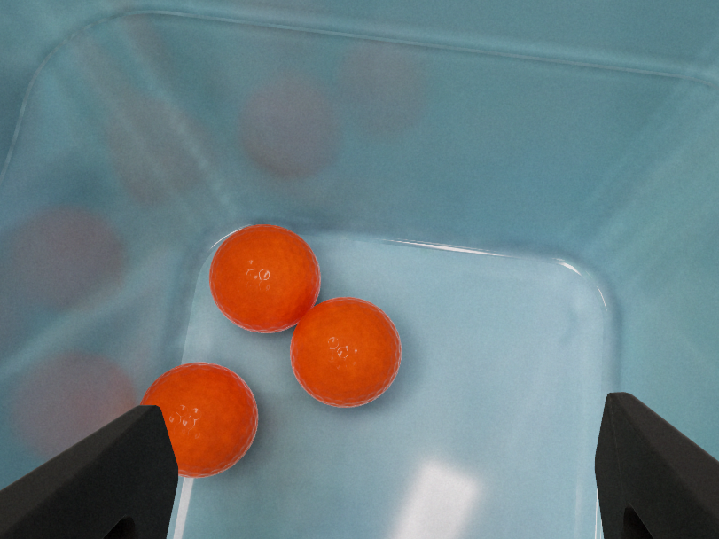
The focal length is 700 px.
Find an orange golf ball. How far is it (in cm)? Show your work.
Location: (340, 339)
Edge pixels: (289, 352), (401, 352)
Size in pixels = 401 - 289 = 112 px
Actual size ~ 4.2 cm
Depth = focal length * actual size / size in pixels = 700 * 4.2 / 112 = 26.2 cm
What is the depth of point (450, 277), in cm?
30.7
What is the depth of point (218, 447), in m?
0.248
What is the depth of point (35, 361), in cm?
19.5
